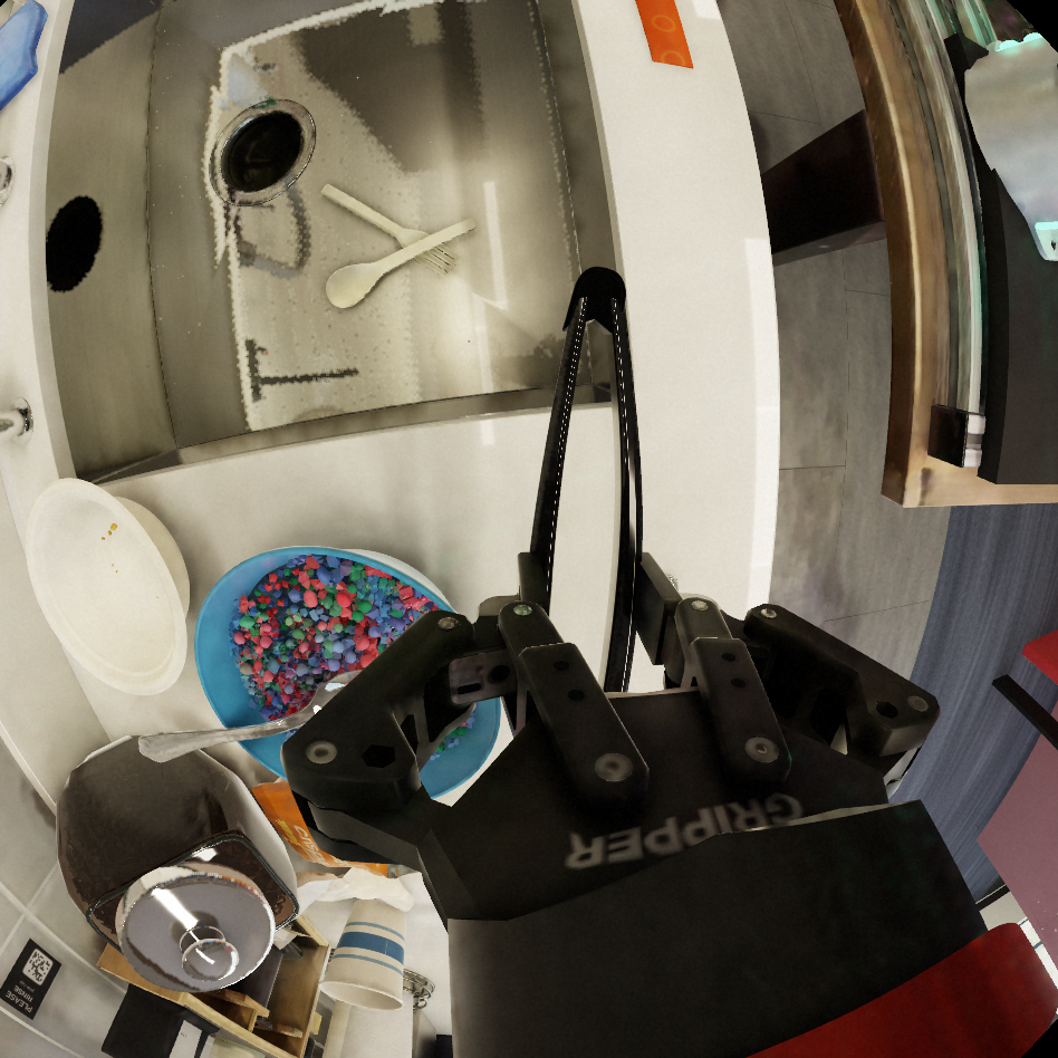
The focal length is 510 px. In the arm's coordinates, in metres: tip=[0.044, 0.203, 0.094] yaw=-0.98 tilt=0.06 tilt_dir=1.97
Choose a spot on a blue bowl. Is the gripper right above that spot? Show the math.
Blue bowl: at (210, 673)
Spot straight below the gripper: (559, 491)
Gap right in the picture ≈ -0.200 m
Gap up in the picture ≈ -0.092 m
Picture right, in the arm's axes = (cos(yaw), sin(yaw)) = (cos(-0.98), sin(-0.98)) = (0.557, -0.830)
Picture up, in the arm's axes = (-sin(yaw), cos(yaw)) = (0.830, 0.557)
Move = gap right × picture right + gap up × picture up = -0.200 × (0.557, -0.830) + (-0.092) × (0.830, 0.557) = (-0.188, 0.115) m
Goal = tip + move = (0.044, 0.203) + (-0.188, 0.115) = (-0.144, 0.318) m
Distance to move = √((-0.188)² + 0.115²) = 0.220 m
Lined up (within 0.02 m)? 0.220 ≥ 0.02, so no
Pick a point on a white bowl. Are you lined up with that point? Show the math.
White bowl: at (112, 552)
Spot straight below the gripper: (559, 491)
Gap right in the picture ≈ -0.321 m
Gap up in the picture ≈ -0.044 m
Picture right, in the arm's axes = (cos(yaw), sin(yaw)) = (cos(-0.98), sin(-0.98)) = (0.557, -0.830)
Picture up, in the arm's axes = (-sin(yaw), cos(yaw)) = (0.830, 0.557)
Move = gap right × picture right + gap up × picture up = -0.321 × (0.557, -0.830) + (-0.044) × (0.830, 0.557) = (-0.215, 0.242) m
Goal = tip + move = (0.044, 0.203) + (-0.215, 0.242) = (-0.171, 0.445) m
Distance to move = √((-0.215)² + 0.242²) = 0.324 m
Lined up (within 0.02 m)? 0.324 ≥ 0.02, so no
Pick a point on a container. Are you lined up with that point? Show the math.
Container: at (143, 823)
Spot straight below the gripper: (559, 491)
Gap right in the picture ≈ -0.292 m
Gap up in the picture ≈ -0.217 m
Picture right, in the arm's axes = (cos(yaw), sin(yaw)) = (cos(-0.98), sin(-0.98)) = (0.557, -0.830)
Picture up, in the arm's axes = (-sin(yaw), cos(yaw)) = (0.830, 0.557)
Move = gap right × picture right + gap up × picture up = -0.292 × (0.557, -0.830) + (-0.217) × (0.830, 0.557) = (-0.343, 0.121) m
Goal = tip + move = (0.044, 0.203) + (-0.343, 0.121) = (-0.299, 0.324) m
Distance to move = √((-0.343)² + 0.121²) = 0.364 m
Lined up (within 0.02 m)? 0.364 ≥ 0.02, so no
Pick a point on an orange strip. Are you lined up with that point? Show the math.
Orange strip: at (672, 40)
Spot straight below the gripper: (559, 491)
Gap right in the picture ≈ 0.062 m
Gap up in the picture ≈ 0.270 m
Picture right, in the arm's axes = (cos(yaw), sin(yaw)) = (cos(-0.98), sin(-0.98)) = (0.557, -0.830)
Picture up, in the arm's axes = (-sin(yaw), cos(yaw)) = (0.830, 0.557)
Move = gap right × picture right + gap up × picture up = 0.062 × (0.557, -0.830) + 0.270 × (0.830, 0.557) = (0.259, 0.099) m
Goal = tip + move = (0.044, 0.203) + (0.259, 0.099) = (0.303, 0.302) m
Distance to move = √(0.259² + 0.099²) = 0.277 m
Lined up (within 0.02 m)? 0.277 ≥ 0.02, so no
